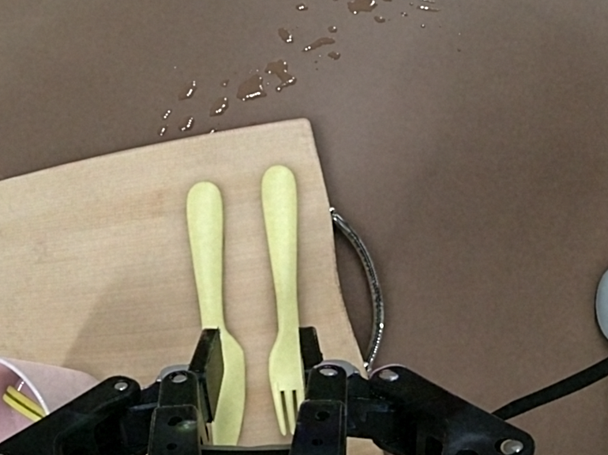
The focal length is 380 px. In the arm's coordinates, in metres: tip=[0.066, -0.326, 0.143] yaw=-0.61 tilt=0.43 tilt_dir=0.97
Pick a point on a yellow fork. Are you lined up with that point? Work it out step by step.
Yellow fork: at (279, 242)
Where the gripper would land: (270, 346)
Gap right in the image ≈ 0.010 m
Gap up in the image ≈ 0.059 m
Image right, in the arm's axes = (cos(yaw), sin(yaw)) = (cos(-0.61), sin(-0.61)) = (0.820, -0.573)
Image up, in the arm's axes = (-sin(yaw), cos(yaw)) = (0.573, 0.820)
Move = gap right × image right + gap up × image up = 0.010 × (0.820, -0.573) + 0.059 × (0.573, 0.820) = (0.042, 0.043) m
Target = tip + move = (0.066, -0.326) + (0.042, 0.043) = (0.108, -0.283) m
Length of the move = √(0.042² + 0.043²) = 0.060 m
Lined up (within 0.02 m)? 0.060 ≥ 0.02, so no
